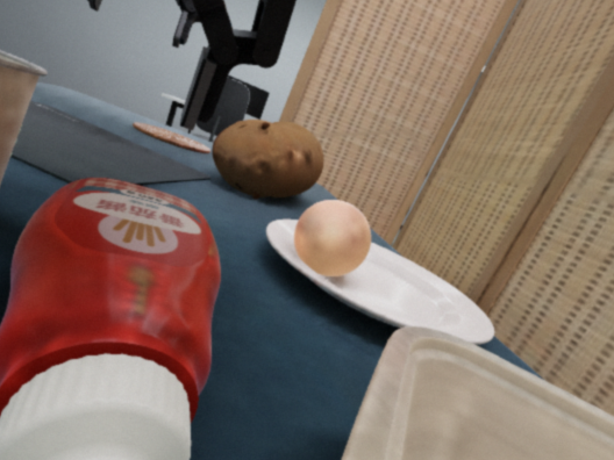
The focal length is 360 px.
Could you check which is nearer to the camera, the brown rattan coaster at pixel (181,144) or the brown capybara plush at pixel (262,167)?
[A] the brown capybara plush [B] the brown rattan coaster
Answer: A
Could you check which is nearer to the camera, the point at (582,196) or the point at (484,382)?
[A] the point at (582,196) [B] the point at (484,382)
Answer: B
Could you check which is nearer to the camera, the point at (356,221) or the point at (233,333)?
[A] the point at (356,221) [B] the point at (233,333)
Answer: B
Could you check which is nearer to the camera, the point at (421,76) or the point at (594,360)?
[A] the point at (594,360) [B] the point at (421,76)
Answer: A
Is the point at (345,245) less than 10 cm away from where the picture was taken?
[A] No [B] Yes
Answer: A
So how far is the brown rattan coaster at pixel (181,144) from the brown capybara plush at pixel (262,167)?
[A] 16.3 cm [B] 28.1 cm
Answer: B
Measure the point at (582,196) to the point at (345,245), straight line.
[A] 136.5 cm [B] 33.4 cm [C] 53.4 cm [D] 85.4 cm
Answer: C
